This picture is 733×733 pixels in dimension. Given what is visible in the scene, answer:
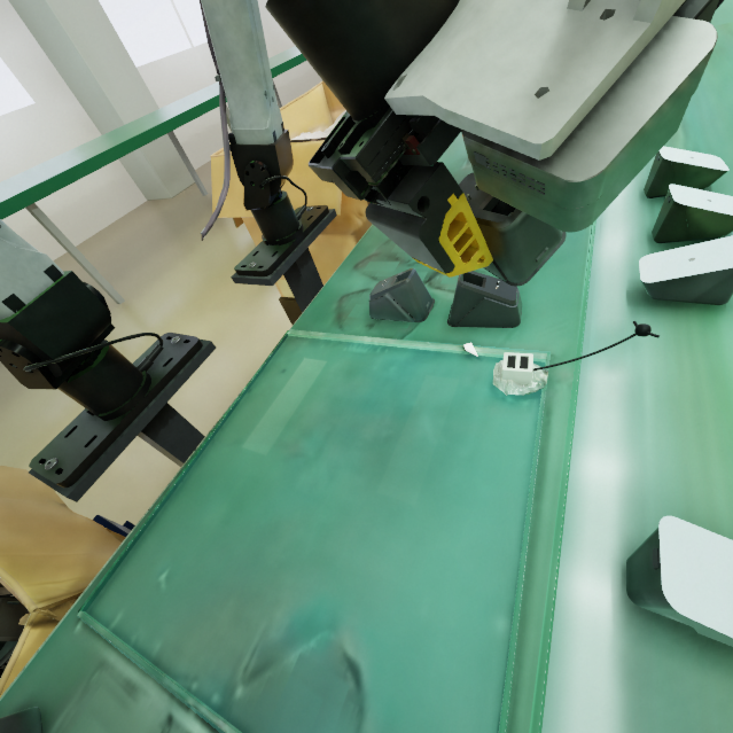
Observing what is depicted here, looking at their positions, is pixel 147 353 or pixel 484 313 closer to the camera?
pixel 484 313

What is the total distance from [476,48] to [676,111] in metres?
0.050

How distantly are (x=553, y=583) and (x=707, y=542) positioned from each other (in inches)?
2.86

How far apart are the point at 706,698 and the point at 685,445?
134 millimetres

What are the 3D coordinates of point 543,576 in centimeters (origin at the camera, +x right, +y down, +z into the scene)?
(9.7, 11.6, 19.2)

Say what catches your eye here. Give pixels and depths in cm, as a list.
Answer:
- charging dock [699, 274]: 27.5 cm
- glass plate [289, 543]: 23.9 cm

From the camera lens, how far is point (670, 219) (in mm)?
340

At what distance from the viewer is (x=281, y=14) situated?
116 mm

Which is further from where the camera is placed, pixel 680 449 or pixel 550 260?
pixel 550 260

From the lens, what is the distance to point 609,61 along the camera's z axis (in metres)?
0.075

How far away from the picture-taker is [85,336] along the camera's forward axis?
31.5cm

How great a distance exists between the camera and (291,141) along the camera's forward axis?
65.9cm

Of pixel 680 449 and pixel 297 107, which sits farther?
pixel 297 107

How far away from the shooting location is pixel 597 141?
80 millimetres

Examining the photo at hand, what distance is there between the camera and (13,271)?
0.264m

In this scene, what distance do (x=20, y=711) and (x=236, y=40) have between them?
23.37 inches

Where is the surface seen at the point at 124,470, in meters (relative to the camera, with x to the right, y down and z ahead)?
(-0.908, 0.392, 1.312)

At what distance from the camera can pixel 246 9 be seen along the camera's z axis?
0.367 m
